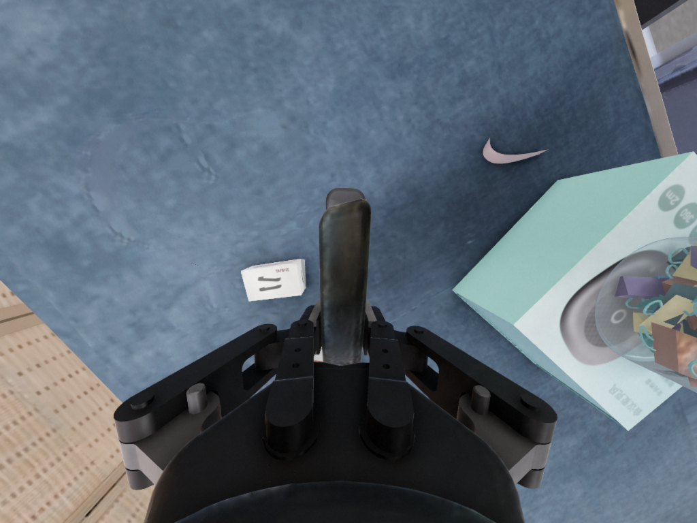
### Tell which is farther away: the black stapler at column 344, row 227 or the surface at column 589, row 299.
I'd go with the surface at column 589, row 299.

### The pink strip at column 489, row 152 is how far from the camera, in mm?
Around 224 mm.

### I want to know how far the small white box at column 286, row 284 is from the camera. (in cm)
It's 22.2 cm away.

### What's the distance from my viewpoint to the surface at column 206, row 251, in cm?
That's 24.2 cm.

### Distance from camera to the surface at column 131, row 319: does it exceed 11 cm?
Yes.

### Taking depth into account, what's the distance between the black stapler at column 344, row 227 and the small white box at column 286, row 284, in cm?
I get 14.8 cm.

